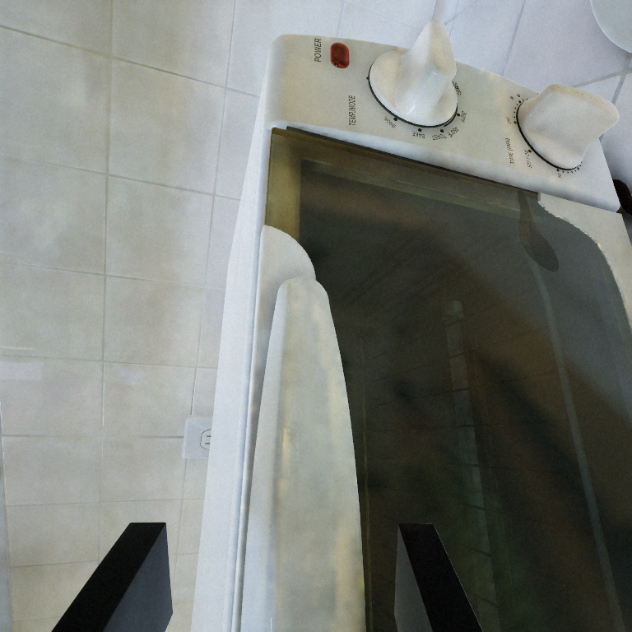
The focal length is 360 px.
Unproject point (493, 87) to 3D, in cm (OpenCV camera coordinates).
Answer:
(8.5, -10.9, 17.2)

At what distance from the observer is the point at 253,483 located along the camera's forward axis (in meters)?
0.080

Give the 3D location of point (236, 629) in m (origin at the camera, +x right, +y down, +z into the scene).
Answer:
(-0.018, 0.071, 0.081)

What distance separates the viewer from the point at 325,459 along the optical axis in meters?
0.069

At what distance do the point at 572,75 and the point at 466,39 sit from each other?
0.540 ft

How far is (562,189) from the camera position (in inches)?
6.59

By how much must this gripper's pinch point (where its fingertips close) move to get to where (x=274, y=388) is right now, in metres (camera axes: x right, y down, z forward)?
(-0.003, -0.034, 0.005)

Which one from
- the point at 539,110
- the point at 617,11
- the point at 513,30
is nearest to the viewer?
the point at 539,110

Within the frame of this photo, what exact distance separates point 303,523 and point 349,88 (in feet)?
0.508

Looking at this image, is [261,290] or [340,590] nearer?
[340,590]

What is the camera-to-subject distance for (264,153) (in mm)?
133

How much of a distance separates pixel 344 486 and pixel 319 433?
1.1 cm

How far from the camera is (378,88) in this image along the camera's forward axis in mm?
146

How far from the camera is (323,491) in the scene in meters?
0.066

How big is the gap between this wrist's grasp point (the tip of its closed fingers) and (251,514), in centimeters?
1.1

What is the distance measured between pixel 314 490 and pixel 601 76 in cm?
29.5

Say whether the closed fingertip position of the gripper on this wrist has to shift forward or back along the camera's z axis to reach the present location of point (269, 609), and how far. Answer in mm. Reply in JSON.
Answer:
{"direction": "back", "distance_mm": 16}

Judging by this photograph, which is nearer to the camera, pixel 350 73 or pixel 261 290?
pixel 261 290

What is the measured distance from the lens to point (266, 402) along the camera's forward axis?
0.270 feet

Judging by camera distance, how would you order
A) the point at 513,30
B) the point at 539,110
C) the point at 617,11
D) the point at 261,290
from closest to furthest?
the point at 261,290 → the point at 539,110 → the point at 617,11 → the point at 513,30

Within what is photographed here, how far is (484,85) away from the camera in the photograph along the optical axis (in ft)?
0.559

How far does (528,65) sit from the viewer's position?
10.86 inches

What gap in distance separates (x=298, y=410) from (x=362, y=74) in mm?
146

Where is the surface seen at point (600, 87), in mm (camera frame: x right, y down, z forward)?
(174, -140, 220)

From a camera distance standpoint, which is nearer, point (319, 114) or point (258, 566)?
point (258, 566)

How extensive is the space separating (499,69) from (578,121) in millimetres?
194

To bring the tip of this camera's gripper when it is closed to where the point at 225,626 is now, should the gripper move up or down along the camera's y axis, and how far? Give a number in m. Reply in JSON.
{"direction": "down", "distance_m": 0.025}
